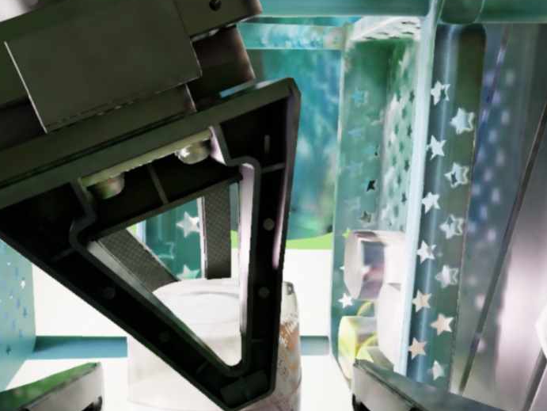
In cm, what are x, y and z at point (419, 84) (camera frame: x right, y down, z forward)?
(7.6, -6.3, 29.8)

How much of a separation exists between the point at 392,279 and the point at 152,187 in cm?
29.9

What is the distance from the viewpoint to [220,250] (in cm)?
19.2

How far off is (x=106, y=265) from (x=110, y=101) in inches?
1.37

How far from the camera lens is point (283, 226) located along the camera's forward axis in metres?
0.13

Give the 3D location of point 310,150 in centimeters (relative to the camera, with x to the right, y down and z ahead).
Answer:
(3.7, -5.6, 57.7)

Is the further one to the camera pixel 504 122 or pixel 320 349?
pixel 320 349

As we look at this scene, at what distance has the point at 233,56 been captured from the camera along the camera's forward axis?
0.450 ft

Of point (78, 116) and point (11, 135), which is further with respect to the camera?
point (11, 135)

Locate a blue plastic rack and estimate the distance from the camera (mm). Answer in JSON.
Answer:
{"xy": [469, 0], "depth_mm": 282}

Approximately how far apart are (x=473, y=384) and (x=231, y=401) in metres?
0.30

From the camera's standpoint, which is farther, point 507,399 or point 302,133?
point 302,133

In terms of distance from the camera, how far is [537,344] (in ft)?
1.07

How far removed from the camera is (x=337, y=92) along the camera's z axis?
56.0 centimetres

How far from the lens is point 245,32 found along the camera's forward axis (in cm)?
44.4

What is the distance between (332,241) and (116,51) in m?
0.40

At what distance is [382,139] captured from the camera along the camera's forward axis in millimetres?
475

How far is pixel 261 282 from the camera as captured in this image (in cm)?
14.2
